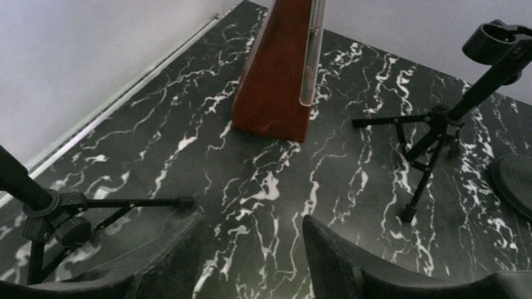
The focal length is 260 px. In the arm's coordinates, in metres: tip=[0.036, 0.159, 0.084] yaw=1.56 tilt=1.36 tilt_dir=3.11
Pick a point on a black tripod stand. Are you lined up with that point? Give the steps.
Black tripod stand: at (42, 209)
Going straight down, the gripper lands at: (237, 271)
Gap right in the picture ≈ -0.142 m
Gap up in the picture ≈ 0.020 m
Picture right, in the arm's axes = (cos(yaw), sin(yaw)) = (cos(1.56), sin(1.56)) = (0.011, 1.000)
Picture up, in the arm's axes = (-sin(yaw), cos(yaw)) = (-1.000, 0.011)
Move = gap right * picture right + gap up * picture up = -0.142 * (0.011, 1.000) + 0.020 * (-1.000, 0.011) = (-0.022, -0.142) m
New position = tip + move = (0.036, 0.159) + (-0.022, -0.142) = (0.014, 0.017) m
Length of the move = sqrt((-0.022)^2 + (-0.142)^2) = 0.144 m
Lined up (within 0.02 m)? 0.144 >= 0.02, so no
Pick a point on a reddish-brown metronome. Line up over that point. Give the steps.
Reddish-brown metronome: at (260, 85)
Going straight down, the gripper lands at: (237, 271)
Gap right in the picture ≈ 0.013 m
Gap up in the picture ≈ 0.186 m
Picture right, in the arm's axes = (cos(yaw), sin(yaw)) = (cos(1.56), sin(1.56)) = (0.011, 1.000)
Picture up, in the arm's axes = (-sin(yaw), cos(yaw)) = (-1.000, 0.011)
Move = gap right * picture right + gap up * picture up = 0.013 * (0.011, 1.000) + 0.186 * (-1.000, 0.011) = (-0.186, 0.015) m
New position = tip + move = (0.036, 0.159) + (-0.186, 0.015) = (-0.150, 0.174) m
Length of the move = sqrt((-0.186)^2 + 0.015^2) = 0.187 m
Already lined up (within 0.02 m)? 0.187 >= 0.02, so no
